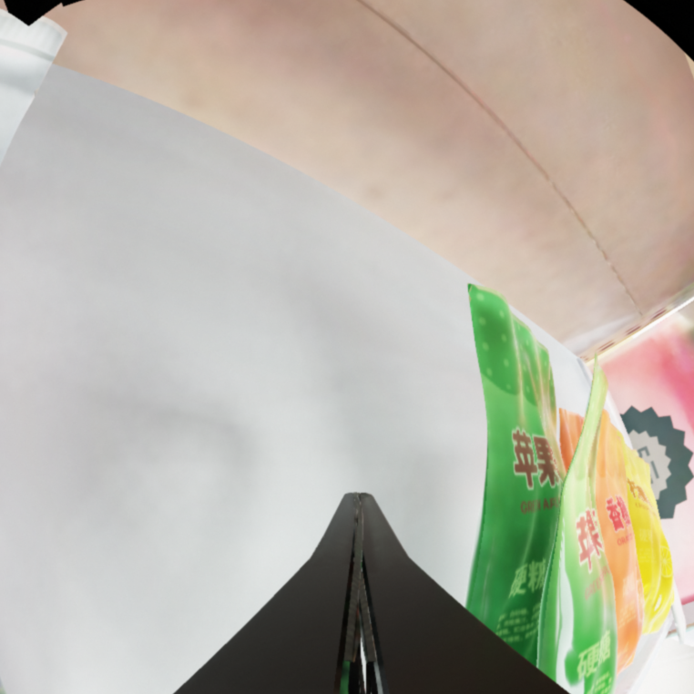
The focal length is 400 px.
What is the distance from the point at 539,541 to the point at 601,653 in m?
0.052

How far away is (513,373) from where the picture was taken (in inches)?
5.24

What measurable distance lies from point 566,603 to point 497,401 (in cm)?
7.0

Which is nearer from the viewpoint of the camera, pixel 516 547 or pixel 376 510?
pixel 376 510

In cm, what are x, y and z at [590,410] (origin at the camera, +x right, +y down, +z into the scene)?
(8.0, 2.0, 11.4)

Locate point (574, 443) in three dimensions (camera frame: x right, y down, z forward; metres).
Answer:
(0.144, 0.060, 0.221)

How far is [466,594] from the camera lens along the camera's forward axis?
0.364ft

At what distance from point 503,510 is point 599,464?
119mm

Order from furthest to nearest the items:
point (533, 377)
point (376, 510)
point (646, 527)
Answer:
point (646, 527)
point (533, 377)
point (376, 510)

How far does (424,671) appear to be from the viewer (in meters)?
0.033

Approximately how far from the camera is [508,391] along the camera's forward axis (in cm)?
13.0

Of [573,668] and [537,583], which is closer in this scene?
[573,668]

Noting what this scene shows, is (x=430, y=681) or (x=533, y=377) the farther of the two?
(x=533, y=377)

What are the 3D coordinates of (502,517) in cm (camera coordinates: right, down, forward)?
(4.9, 5.4, 11.3)

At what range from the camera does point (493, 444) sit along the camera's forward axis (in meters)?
0.119

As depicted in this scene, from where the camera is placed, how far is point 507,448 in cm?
12.1

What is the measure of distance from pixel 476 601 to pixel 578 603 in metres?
0.034

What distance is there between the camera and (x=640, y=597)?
0.179 m

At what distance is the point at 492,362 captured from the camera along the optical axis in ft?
0.423

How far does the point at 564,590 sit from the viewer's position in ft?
0.302

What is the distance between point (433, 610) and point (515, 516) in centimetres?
8.6

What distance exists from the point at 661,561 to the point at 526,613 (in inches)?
10.49

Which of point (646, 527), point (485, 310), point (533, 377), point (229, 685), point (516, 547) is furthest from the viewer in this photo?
point (646, 527)
